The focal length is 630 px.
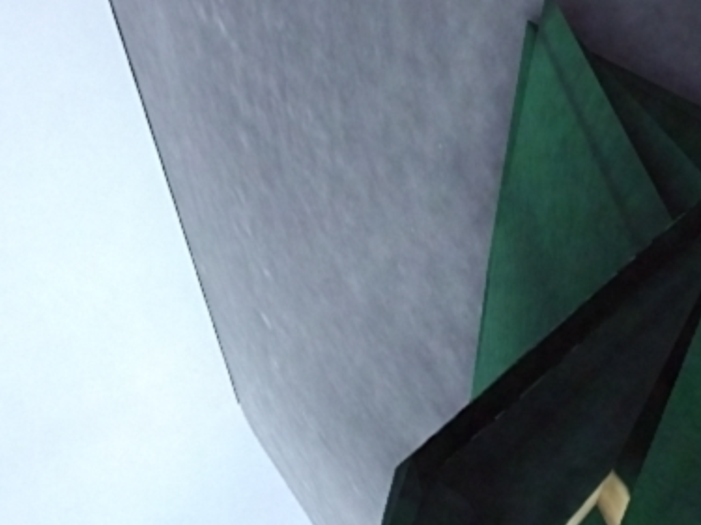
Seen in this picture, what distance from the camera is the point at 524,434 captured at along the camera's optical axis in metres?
0.06

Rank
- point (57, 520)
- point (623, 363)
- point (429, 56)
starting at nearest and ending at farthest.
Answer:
point (623, 363)
point (429, 56)
point (57, 520)

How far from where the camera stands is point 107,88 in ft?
1.81

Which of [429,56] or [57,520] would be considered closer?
[429,56]

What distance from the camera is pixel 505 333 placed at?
0.571 ft

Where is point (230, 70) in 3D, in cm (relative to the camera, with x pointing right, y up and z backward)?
(-6.2, 10.0, -34.7)

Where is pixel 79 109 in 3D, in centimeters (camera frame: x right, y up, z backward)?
(-22.2, 12.3, -54.9)

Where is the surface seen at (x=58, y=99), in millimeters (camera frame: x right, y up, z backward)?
(-233, 127, -536)

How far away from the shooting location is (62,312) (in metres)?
0.66

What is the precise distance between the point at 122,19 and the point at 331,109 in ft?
1.03

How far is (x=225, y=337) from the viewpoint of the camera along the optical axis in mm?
757

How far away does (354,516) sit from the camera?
575 millimetres

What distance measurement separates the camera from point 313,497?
0.73m

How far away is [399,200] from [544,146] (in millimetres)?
112

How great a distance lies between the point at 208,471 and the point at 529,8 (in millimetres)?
964

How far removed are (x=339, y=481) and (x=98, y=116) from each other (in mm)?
383

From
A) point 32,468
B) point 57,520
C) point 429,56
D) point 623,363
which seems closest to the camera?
point 623,363

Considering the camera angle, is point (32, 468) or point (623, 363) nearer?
point (623, 363)

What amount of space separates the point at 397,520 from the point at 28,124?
1.818ft

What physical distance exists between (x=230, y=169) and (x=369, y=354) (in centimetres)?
16.3

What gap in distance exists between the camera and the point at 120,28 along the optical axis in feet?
1.72

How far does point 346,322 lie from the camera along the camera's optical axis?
35.9cm
